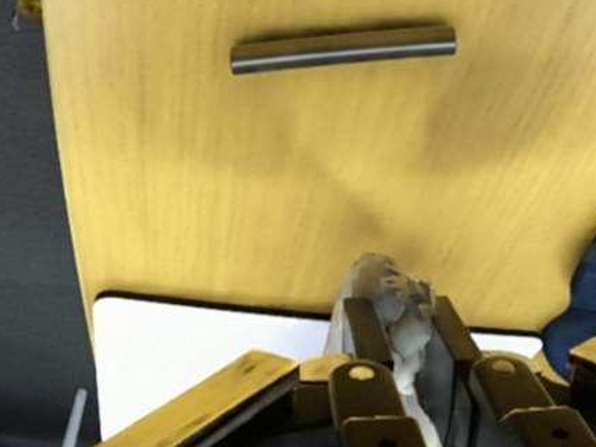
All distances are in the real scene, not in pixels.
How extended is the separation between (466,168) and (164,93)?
98mm

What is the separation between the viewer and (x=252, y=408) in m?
0.111

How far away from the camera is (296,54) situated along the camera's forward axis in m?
0.176

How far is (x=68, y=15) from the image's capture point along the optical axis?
173 millimetres

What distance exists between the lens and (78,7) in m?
0.171

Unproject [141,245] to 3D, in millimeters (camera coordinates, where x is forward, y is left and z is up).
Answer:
(252, 57, -8)

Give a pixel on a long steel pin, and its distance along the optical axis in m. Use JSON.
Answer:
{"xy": [399, 49], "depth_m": 0.174}

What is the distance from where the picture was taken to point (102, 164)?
0.219m

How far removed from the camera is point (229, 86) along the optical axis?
19.4 cm

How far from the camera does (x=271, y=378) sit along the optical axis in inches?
4.56

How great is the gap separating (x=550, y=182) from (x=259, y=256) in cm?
10.7

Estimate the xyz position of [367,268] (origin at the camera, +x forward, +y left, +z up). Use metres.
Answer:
(0.170, -0.017, -0.011)

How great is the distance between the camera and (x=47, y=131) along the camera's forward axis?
121.5 centimetres
